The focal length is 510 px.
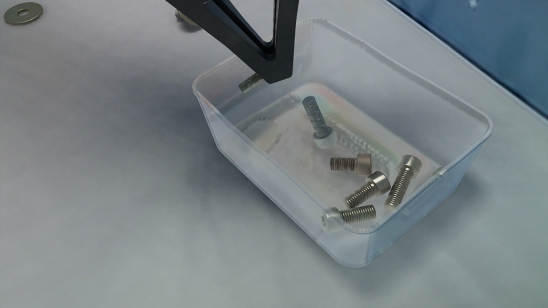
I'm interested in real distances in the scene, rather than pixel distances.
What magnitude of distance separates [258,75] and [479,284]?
0.158 metres

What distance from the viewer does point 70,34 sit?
41.6 centimetres

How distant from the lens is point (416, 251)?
0.267 m

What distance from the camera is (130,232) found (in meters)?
0.284

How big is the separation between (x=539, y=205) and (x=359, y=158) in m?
0.102

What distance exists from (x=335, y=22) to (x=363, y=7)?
3.1 centimetres

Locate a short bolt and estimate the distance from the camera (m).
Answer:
(375,180), 0.280 m

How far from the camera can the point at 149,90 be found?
36.4 cm

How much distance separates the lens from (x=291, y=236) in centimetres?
27.7

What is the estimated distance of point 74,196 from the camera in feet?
0.996

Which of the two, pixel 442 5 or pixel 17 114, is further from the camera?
pixel 442 5

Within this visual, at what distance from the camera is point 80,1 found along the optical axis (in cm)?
44.9

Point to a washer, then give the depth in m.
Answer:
[31,7], 0.442 m

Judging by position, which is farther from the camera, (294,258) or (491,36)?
(491,36)

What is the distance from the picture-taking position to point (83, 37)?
0.412 m

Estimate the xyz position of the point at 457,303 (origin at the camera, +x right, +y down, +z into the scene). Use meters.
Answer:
(0.089, 0.073, 0.247)

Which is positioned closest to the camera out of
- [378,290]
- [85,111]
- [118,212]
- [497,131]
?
[378,290]

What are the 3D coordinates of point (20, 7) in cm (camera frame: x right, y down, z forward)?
(-21.9, -12.6, 44.1)

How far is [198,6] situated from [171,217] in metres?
0.120
